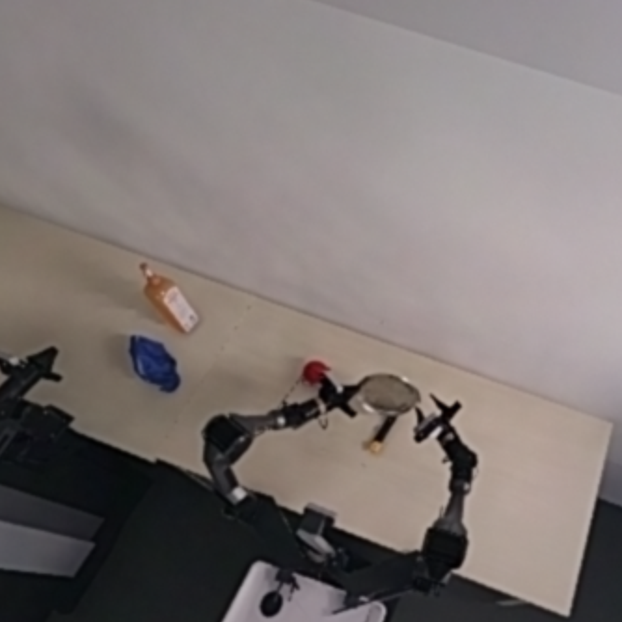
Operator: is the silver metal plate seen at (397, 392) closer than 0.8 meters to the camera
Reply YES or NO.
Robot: NO
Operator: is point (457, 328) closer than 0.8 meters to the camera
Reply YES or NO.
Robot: NO
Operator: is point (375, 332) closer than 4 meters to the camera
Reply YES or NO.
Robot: YES
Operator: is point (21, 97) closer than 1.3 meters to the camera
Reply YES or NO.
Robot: NO
